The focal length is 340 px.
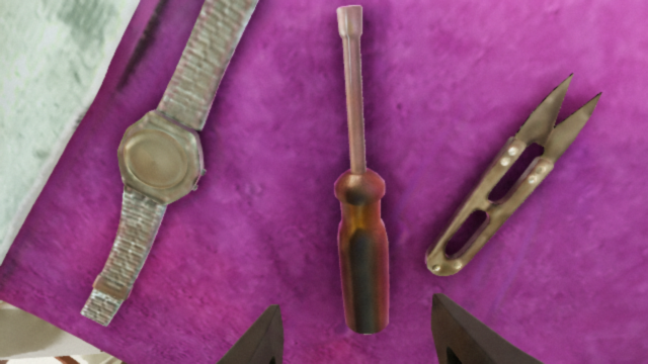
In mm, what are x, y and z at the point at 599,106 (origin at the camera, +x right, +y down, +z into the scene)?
(107, -29, 132)

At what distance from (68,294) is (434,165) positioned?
19.2cm

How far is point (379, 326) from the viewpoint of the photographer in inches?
5.86

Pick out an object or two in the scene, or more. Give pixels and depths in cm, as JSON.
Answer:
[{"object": "silver watch", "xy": [156, 155], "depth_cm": 13.4}, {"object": "red black nut driver", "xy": [365, 262], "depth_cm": 13.5}, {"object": "thread snips", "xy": [508, 204], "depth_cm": 14.2}]

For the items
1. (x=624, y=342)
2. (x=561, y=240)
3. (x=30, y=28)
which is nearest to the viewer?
(x=30, y=28)

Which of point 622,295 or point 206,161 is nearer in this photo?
point 206,161

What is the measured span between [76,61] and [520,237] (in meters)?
0.20

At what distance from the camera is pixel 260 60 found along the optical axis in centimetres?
12.8

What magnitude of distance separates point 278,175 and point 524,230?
0.374 ft

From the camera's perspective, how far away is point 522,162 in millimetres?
141

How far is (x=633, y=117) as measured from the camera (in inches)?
5.23

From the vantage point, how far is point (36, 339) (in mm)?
625

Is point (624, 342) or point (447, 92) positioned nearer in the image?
point (447, 92)

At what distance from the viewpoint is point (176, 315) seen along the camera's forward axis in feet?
0.58

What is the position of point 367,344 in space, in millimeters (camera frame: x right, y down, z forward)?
(23, 88, 183)

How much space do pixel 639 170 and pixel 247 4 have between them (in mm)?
169

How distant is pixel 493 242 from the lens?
6.17 inches

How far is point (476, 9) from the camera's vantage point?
120 mm
